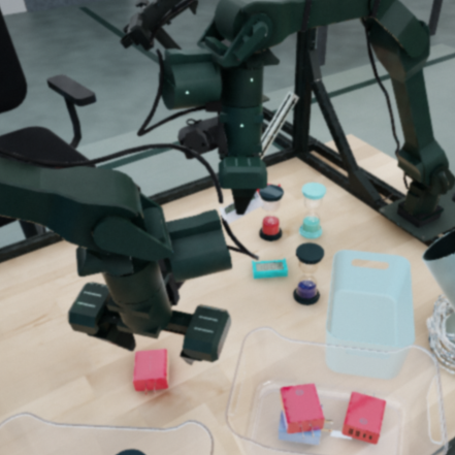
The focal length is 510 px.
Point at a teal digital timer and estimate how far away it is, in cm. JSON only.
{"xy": [264, 271], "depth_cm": 91.1}
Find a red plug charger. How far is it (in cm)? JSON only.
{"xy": [144, 377], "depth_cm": 72.6}
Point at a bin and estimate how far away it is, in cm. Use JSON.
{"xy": [377, 303], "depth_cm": 86.8}
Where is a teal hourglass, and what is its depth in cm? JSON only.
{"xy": [311, 196], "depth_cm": 93.5}
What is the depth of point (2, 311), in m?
0.860
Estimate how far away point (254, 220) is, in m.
1.049
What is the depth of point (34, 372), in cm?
76.5
